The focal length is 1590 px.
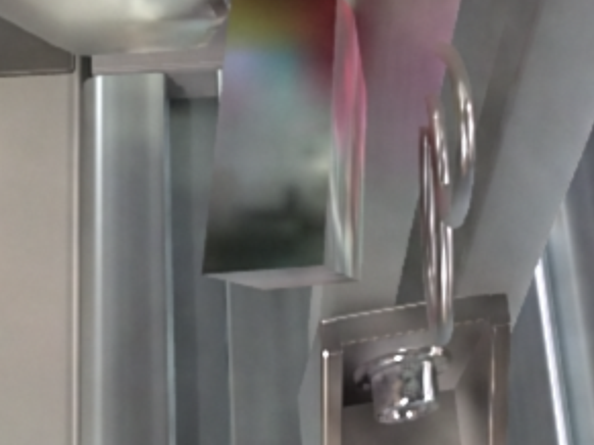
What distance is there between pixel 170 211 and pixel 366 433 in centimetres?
5.8

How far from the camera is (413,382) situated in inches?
9.06

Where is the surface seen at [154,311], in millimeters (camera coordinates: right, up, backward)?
(-24, -15, -263)

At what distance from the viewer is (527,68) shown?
6.72 inches

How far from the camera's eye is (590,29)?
16.4cm

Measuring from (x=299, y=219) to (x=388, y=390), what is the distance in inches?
4.10

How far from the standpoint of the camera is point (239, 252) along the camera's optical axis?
0.423 ft

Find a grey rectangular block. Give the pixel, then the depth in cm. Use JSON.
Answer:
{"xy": [284, 135], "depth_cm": 13.6}

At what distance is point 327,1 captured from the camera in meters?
0.145

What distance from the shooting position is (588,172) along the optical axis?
274 mm

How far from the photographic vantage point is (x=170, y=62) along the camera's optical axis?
282 millimetres

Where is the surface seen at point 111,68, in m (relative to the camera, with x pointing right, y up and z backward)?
(-0.033, 0.027, -0.282)

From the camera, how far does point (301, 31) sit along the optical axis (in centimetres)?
14.3
